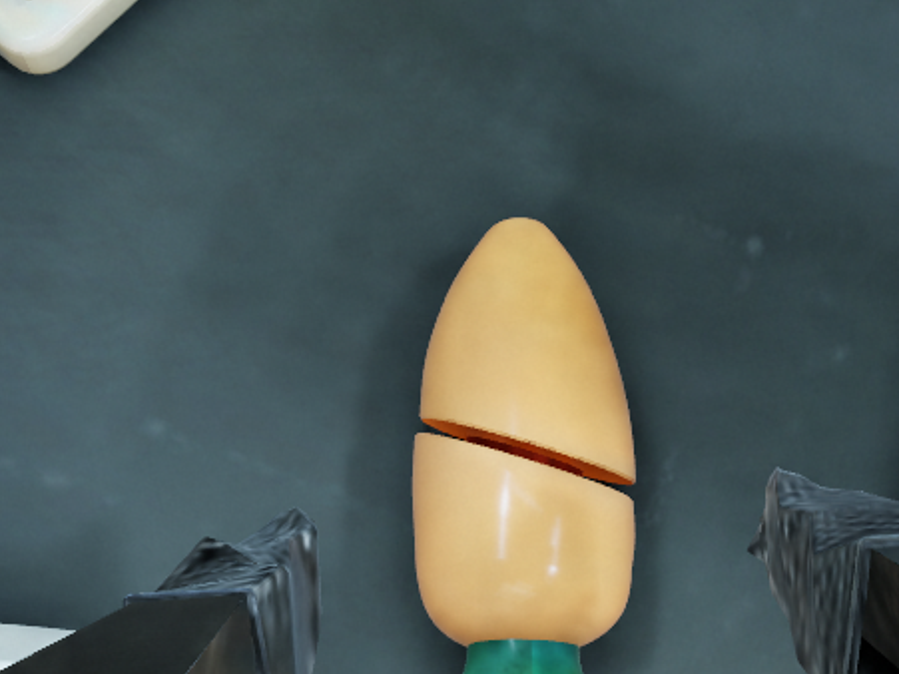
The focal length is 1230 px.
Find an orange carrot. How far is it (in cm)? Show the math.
Location: (519, 521)
Endpoints: (416, 573), (629, 585)
Apparent size = √((629 - 416)² + (585 - 573)²) = 213 px
Real size ≈ 3.2 cm
Distance = focal length × real size / apparent size = 1230 × 3.2 / 213 = 18.5 cm
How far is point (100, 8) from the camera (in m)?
0.230
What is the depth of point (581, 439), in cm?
18.3
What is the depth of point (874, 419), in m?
0.220
